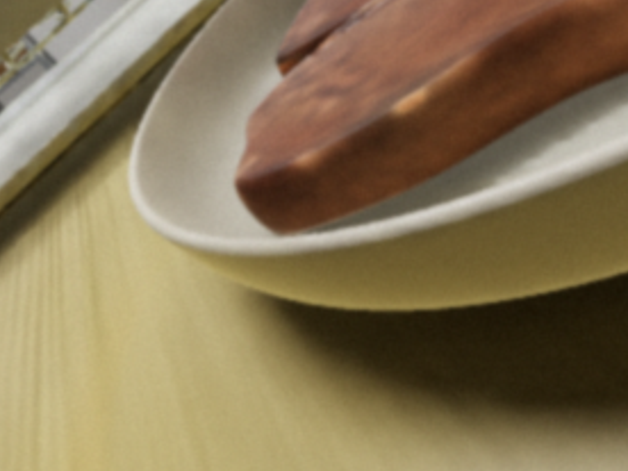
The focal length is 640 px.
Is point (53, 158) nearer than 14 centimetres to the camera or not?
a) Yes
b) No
b)
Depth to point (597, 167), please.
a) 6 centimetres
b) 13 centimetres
a)
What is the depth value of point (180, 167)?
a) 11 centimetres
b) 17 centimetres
b)
